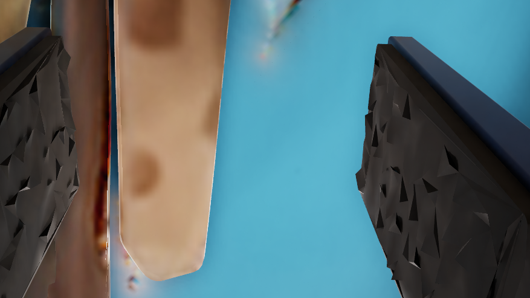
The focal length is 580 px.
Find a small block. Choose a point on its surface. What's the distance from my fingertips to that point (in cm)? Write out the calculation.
Where the fingertips would meet: at (221, 116), depth ~ 9.1 cm
Small block: at (164, 96), depth ~ 10.0 cm
Forward = object depth - fingertip depth = 10.0 - 9.1 = 0.9 cm
Right of the fingertips ~ -1.1 cm
Down from the fingertips ~ -0.4 cm
Straight-line distance = sqrt(forward**2 + right**2 + down**2) = sqrt(0.9**2 + (-1.1)**2 + (-0.4)**2) = 1.5 cm
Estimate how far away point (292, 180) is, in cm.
12.8
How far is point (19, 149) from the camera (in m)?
0.066
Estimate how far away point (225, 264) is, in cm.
12.9
